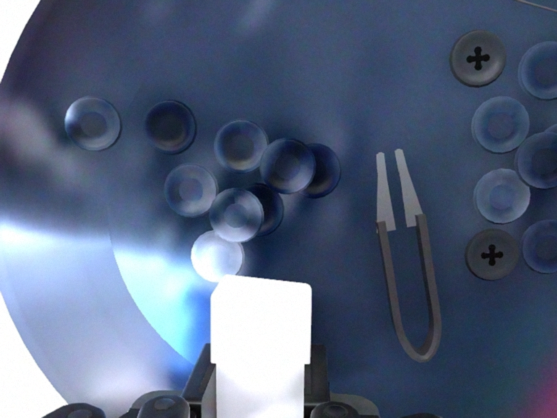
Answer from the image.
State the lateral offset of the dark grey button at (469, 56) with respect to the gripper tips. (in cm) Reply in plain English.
Measured left/right from the fingertips, the dark grey button at (469, 56) sits 6.8 cm to the right.
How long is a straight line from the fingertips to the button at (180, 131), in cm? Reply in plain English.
The button at (180, 131) sits 8.8 cm from the gripper's fingertips.
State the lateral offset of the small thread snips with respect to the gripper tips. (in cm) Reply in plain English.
Relative to the jaws, the side-to-side position of the small thread snips is 4.1 cm to the right.
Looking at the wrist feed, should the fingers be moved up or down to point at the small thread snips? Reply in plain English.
For the jaws to point directly at the small thread snips, the camera frame direction is up.
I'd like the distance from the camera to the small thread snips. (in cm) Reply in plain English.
The distance from the camera to the small thread snips comes out to 16.9 cm.
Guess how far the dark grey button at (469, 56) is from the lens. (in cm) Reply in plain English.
The dark grey button at (469, 56) has a depth from the camera of 16.3 cm.
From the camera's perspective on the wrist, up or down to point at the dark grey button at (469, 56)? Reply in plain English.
For the fingers to point right at the dark grey button at (469, 56), the wrist-cam view says move up.
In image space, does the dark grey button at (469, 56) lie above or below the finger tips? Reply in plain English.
In the image, the dark grey button at (469, 56) is above the finger tips.
